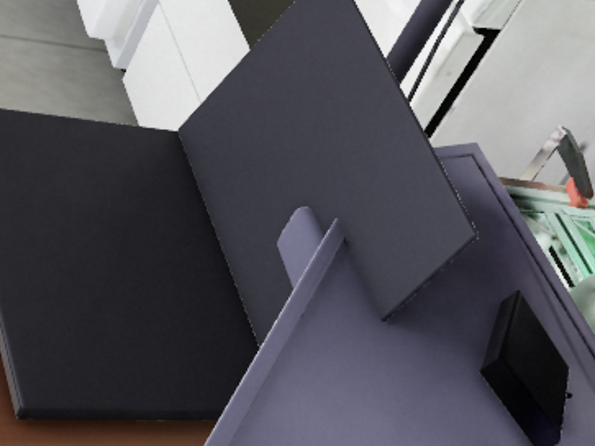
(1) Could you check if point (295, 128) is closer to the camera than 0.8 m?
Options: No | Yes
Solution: No
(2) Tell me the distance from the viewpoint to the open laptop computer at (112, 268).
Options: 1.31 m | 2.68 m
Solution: 1.31 m
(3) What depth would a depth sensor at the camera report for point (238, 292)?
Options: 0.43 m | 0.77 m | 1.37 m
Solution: 1.37 m
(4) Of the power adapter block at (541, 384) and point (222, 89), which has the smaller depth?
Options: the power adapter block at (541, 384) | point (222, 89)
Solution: the power adapter block at (541, 384)
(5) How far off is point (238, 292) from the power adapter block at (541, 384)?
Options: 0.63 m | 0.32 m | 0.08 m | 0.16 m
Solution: 0.32 m
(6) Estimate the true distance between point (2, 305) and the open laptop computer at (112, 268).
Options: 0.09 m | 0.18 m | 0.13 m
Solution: 0.13 m
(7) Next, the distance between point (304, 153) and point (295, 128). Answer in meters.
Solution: 0.03 m.
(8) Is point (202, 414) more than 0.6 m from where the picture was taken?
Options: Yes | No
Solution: Yes
